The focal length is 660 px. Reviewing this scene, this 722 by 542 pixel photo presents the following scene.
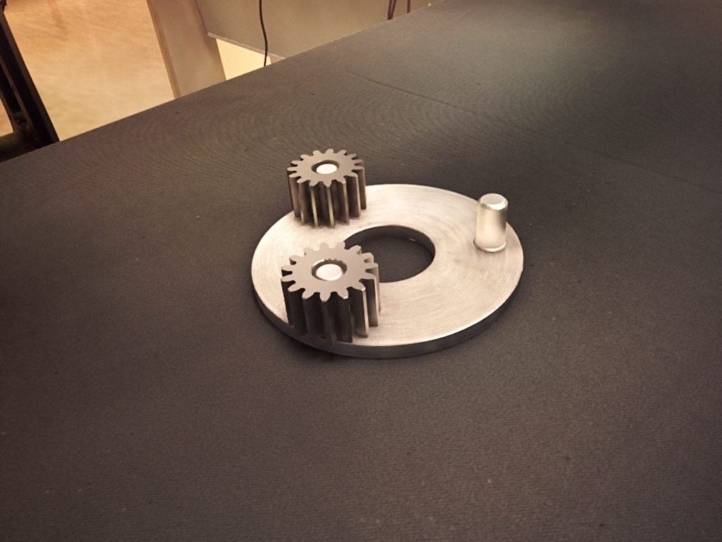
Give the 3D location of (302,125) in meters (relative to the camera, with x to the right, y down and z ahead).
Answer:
(-0.043, -0.107, 0.487)

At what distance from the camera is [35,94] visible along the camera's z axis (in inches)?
28.73

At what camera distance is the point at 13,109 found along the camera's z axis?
2.543 ft

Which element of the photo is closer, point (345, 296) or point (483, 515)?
point (483, 515)

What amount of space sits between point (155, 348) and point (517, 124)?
0.29 metres

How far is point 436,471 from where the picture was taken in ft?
0.79

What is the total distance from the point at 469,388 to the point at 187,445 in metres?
0.12

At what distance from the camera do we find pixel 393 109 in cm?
49.7

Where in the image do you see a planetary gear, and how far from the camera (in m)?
[344, 312], 0.275 m

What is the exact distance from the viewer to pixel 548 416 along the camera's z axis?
0.26 m

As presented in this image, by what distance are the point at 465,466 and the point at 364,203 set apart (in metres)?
0.17

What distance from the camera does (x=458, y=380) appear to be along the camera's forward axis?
0.28 m

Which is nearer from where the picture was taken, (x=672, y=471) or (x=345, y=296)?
(x=672, y=471)

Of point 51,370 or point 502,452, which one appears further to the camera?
point 51,370

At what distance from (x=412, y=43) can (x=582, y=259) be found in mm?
349

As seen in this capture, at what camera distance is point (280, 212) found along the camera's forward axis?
39.2 cm

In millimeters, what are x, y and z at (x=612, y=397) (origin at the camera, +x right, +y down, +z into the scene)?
(100, 50, 263)

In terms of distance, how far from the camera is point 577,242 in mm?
347
